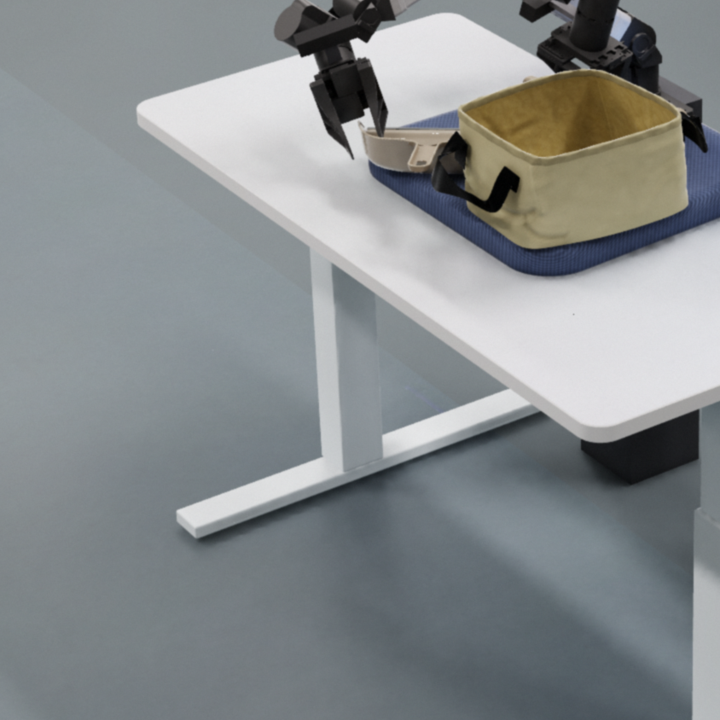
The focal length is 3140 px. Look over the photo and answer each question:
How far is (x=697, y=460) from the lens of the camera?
522.3 cm

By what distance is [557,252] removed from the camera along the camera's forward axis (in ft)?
13.985

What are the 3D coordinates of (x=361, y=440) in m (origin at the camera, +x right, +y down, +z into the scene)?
(0.002, 0.133, 5.166)

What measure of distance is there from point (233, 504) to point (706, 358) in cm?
124.8

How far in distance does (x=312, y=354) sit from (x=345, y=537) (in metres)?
0.607

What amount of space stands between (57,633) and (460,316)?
1.018 meters

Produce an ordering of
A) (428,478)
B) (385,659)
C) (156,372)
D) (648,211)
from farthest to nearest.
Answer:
(156,372) > (428,478) > (385,659) > (648,211)

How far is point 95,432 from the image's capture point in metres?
5.387

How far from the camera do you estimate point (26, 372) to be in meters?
5.580

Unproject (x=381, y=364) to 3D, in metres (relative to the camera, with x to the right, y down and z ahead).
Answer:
(0.038, 0.008, 5.548)

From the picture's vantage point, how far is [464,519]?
509.7cm

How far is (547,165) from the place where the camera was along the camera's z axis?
417.2cm

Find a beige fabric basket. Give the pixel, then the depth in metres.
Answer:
(577, 154), 4.181 metres

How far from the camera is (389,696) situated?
4.681 meters

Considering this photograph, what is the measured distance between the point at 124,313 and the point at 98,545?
77.9cm

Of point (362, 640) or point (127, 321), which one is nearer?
point (362, 640)

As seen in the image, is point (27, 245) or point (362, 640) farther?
point (27, 245)

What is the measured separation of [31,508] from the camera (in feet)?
17.004
